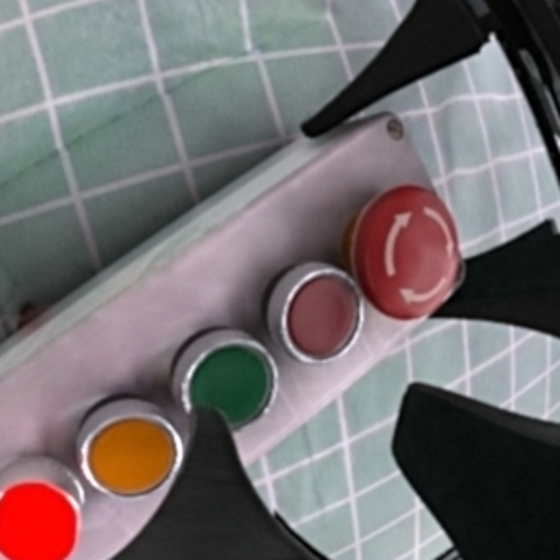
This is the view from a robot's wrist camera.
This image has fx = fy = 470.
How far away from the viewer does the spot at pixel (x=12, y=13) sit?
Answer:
5.6 in
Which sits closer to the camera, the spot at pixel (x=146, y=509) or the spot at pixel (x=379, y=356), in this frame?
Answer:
The spot at pixel (x=146, y=509)
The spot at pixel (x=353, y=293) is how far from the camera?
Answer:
5.1 in
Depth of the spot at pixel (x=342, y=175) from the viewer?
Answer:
5.4 in
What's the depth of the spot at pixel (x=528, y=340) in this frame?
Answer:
11.4 in
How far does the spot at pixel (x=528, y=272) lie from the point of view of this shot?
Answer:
6.0 in
